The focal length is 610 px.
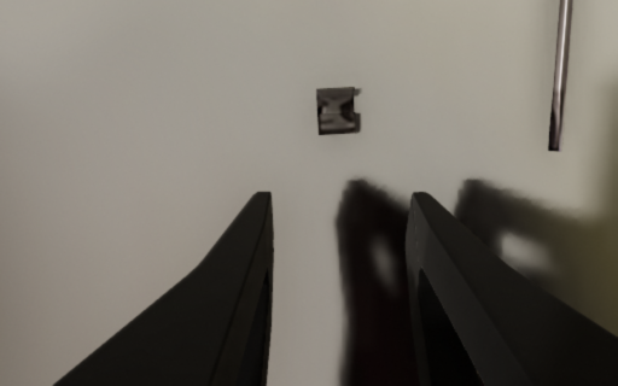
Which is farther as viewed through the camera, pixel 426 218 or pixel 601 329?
pixel 426 218

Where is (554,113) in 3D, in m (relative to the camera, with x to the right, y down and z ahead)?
(0.062, -0.020, 0.153)

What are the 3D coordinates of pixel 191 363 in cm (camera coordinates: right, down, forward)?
(-1.2, 1.7, 6.1)

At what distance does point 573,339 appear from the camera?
6.6cm

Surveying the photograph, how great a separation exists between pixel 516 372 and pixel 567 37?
11.2 cm

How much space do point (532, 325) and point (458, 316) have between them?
16 millimetres

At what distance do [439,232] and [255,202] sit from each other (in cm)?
3.3

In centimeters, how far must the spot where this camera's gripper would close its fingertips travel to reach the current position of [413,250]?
1.6

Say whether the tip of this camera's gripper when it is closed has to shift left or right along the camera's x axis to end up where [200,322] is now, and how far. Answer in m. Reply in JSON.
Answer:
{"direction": "left", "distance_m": 0.018}

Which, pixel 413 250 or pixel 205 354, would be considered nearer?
pixel 205 354

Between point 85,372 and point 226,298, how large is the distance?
0.063 ft

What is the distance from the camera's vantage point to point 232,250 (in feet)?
0.288

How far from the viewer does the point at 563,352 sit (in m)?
0.063

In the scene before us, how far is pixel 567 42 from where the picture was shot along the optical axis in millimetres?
150

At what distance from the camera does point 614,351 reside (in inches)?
2.50

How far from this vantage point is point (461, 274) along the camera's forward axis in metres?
0.081

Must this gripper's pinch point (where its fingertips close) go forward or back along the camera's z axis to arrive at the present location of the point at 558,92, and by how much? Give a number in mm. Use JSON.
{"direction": "forward", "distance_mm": 33}

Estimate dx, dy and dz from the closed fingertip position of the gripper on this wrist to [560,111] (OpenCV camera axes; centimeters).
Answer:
(5.7, -2.5, 3.4)

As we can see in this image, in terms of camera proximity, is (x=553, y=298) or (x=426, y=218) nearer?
(x=553, y=298)

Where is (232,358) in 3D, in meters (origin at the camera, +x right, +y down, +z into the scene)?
(-0.009, 0.019, 0.070)

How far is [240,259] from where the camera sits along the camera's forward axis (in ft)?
0.278

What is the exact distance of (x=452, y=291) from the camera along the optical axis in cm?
8.6

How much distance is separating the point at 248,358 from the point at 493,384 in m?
0.045

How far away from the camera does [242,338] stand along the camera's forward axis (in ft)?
0.254
